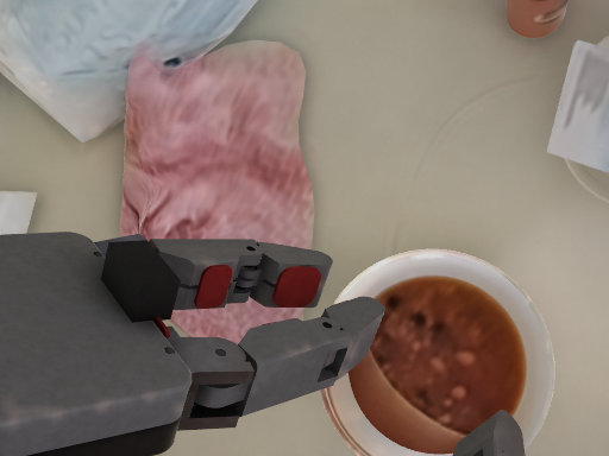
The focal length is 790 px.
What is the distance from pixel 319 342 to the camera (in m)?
0.430

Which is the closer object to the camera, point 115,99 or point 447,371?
point 447,371

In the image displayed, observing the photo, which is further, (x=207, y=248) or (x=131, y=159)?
(x=131, y=159)

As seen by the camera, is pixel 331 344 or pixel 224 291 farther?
pixel 224 291

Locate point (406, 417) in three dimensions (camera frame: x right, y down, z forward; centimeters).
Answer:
(6.8, 12.7, 52.7)

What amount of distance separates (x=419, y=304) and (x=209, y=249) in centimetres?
15.0

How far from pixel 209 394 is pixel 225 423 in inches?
0.81

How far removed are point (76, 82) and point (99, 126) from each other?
1.79 inches

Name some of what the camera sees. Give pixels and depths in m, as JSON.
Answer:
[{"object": "small reddish cylinder container", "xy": [547, 19], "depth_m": 0.547}]

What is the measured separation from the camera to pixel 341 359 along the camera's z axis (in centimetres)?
45.8

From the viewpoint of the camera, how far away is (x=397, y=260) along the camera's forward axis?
0.513m

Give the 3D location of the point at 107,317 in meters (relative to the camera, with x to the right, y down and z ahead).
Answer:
(-0.098, 0.045, 0.390)

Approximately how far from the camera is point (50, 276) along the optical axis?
0.407 meters

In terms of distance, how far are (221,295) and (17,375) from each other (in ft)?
0.569

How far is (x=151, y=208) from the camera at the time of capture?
0.588 m

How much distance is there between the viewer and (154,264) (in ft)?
1.322

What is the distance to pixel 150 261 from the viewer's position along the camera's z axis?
40.4cm

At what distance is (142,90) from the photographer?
1.989 feet
